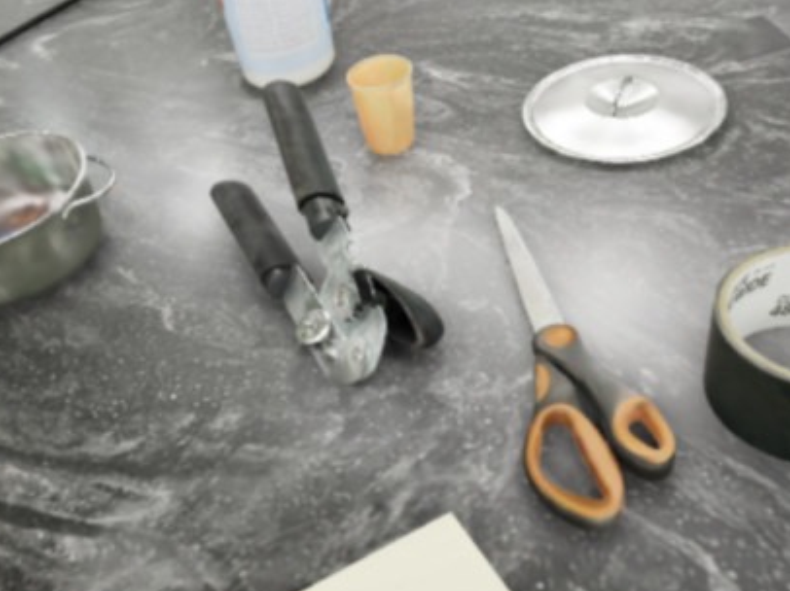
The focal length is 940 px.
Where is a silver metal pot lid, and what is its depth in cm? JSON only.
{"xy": [654, 113], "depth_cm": 57.7}
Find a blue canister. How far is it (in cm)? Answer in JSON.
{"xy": [285, 41], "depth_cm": 66.9}
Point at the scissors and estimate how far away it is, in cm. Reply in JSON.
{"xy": [615, 417], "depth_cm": 41.4}
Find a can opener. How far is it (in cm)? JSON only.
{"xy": [359, 321], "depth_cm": 46.7}
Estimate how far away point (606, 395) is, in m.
0.425
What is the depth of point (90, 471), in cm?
46.7
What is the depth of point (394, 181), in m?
0.593
